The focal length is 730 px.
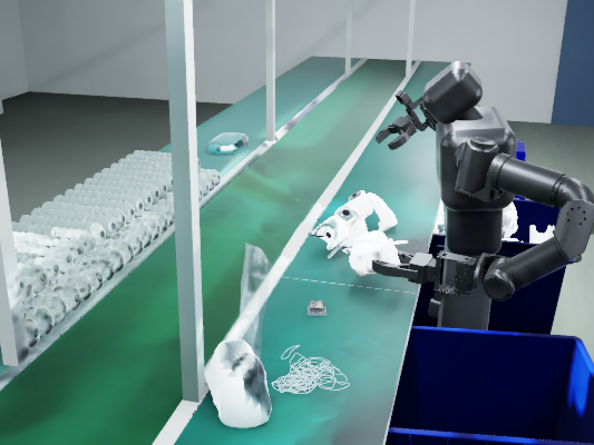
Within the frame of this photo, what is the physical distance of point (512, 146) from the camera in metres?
1.92

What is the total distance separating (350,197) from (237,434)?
115.8 cm

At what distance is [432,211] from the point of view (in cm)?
265.2

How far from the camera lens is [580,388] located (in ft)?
6.01

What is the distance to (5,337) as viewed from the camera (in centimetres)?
164.3

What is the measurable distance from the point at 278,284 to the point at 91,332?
54.0 centimetres

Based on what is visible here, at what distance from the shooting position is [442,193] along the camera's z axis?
2001 mm

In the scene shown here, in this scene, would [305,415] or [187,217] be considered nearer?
[187,217]

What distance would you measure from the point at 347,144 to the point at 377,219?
1025 mm

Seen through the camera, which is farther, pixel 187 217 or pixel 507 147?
pixel 507 147

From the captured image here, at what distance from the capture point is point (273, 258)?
2254mm

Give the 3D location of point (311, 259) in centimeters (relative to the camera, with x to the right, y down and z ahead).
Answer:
(4.5, 11.5, 224.7)

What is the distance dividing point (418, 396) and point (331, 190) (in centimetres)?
105.0

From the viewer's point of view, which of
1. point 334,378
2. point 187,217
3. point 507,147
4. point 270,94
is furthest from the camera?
point 270,94

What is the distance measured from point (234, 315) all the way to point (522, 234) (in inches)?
59.88

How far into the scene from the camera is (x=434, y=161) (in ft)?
10.66

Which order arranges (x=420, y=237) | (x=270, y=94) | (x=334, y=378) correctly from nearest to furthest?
(x=334, y=378) → (x=420, y=237) → (x=270, y=94)

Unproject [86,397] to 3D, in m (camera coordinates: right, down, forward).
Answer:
(-0.455, 0.379, 1.561)

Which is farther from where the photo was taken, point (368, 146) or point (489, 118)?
point (368, 146)

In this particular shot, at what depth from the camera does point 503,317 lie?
8.737 ft

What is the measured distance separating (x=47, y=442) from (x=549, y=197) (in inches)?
48.43

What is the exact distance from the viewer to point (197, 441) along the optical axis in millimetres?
1429

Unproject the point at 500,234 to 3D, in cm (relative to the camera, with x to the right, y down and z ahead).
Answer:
(57.9, 3.3, 207.3)
